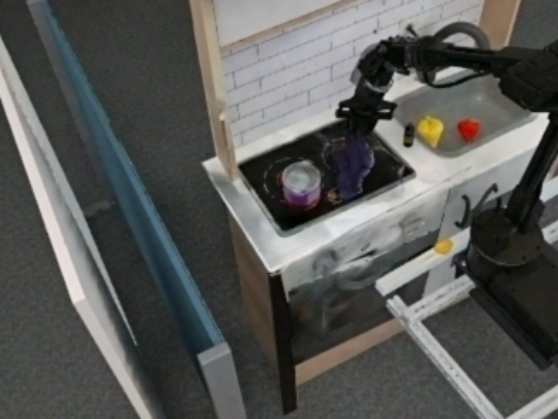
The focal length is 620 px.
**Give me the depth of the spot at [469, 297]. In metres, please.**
1.76

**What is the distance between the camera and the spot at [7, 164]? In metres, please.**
2.14

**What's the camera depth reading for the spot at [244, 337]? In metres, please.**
1.70

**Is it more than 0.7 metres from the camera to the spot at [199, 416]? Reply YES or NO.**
YES

